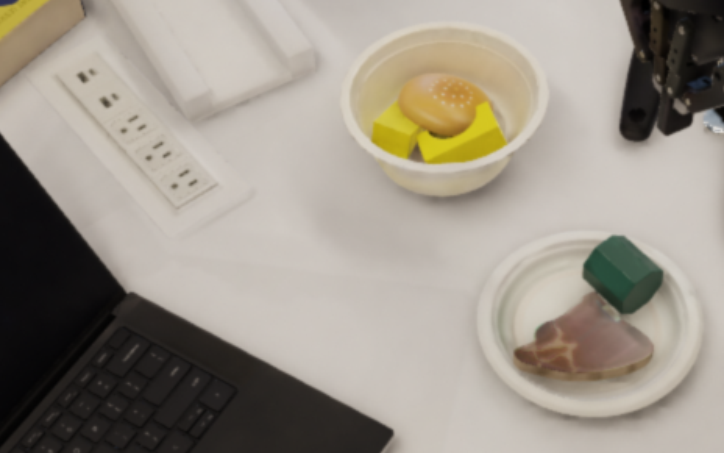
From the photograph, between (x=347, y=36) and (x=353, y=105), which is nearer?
(x=353, y=105)

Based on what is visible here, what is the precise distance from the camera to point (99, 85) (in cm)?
110.5

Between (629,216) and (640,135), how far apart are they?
0.070 metres

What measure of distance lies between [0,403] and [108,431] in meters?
0.076

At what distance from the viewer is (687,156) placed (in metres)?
1.015

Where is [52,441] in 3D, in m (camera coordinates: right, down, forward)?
(-0.204, 0.141, 0.887)

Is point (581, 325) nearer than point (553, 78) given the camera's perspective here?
Yes

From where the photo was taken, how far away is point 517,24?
3.671 feet

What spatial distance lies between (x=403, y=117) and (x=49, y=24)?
0.328 meters

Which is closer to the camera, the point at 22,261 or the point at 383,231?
the point at 22,261

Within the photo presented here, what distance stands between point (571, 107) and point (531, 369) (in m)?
0.256

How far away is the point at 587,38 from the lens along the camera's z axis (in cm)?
110.2

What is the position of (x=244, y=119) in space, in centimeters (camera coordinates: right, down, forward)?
(-9.4, -8.5, 107.5)

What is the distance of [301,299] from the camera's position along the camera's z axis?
96.1cm

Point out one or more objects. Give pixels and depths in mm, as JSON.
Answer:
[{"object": "green toy block", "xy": [620, 258], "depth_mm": 910}, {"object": "white power strip", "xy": [144, 146], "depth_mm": 1059}, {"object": "white tray", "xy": [206, 33], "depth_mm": 1125}]

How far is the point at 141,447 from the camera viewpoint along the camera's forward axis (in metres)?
0.880

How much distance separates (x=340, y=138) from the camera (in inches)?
41.51

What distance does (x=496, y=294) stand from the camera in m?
0.933
